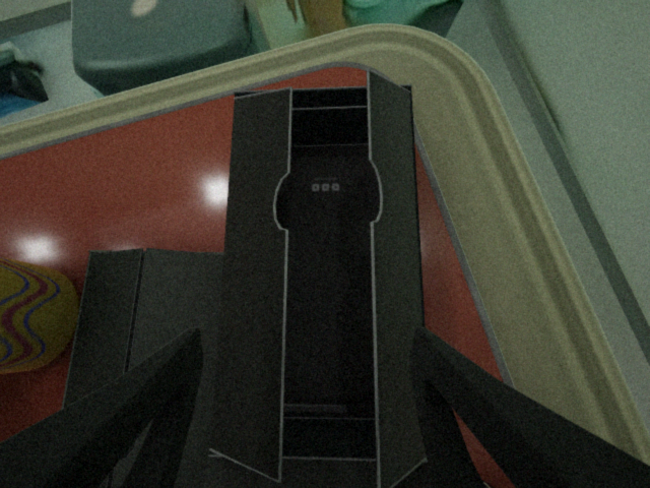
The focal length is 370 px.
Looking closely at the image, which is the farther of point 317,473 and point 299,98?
point 299,98

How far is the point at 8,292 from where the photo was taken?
0.188m

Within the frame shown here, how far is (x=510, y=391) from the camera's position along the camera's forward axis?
7.3 centimetres

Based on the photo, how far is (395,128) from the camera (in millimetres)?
165

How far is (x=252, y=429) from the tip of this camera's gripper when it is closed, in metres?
0.051

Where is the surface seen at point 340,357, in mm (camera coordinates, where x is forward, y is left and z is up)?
(212, -9, -65)

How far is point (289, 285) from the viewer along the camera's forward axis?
0.223 metres

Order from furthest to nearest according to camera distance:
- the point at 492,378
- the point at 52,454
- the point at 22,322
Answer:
the point at 22,322
the point at 492,378
the point at 52,454

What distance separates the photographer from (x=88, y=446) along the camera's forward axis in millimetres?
57

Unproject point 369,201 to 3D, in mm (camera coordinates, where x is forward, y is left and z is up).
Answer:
(232, -28, 27)

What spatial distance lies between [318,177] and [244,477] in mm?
166

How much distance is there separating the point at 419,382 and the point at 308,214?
14.6 centimetres

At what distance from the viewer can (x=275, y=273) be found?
0.144 meters

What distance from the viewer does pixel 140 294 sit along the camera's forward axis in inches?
8.12

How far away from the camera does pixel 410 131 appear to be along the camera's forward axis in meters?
0.184

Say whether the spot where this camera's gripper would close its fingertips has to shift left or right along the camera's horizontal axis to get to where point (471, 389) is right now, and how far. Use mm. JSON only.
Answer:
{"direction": "right", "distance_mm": 35}

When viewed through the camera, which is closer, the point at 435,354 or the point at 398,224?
the point at 435,354

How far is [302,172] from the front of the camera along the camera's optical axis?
0.240 metres

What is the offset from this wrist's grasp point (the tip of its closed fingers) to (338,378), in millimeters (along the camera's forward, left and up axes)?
(97, -13, -46)

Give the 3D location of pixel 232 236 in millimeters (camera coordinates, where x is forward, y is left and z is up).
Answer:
(174, 44, 4)

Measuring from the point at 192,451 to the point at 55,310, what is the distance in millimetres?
114

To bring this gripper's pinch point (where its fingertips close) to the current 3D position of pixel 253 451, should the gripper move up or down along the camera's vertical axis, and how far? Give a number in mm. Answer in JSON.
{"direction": "down", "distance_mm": 46}

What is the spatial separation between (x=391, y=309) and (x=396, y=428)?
0.041m

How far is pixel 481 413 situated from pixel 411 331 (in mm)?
81

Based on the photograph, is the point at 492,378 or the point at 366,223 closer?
the point at 492,378

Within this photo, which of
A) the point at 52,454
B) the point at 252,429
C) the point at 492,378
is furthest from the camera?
the point at 252,429
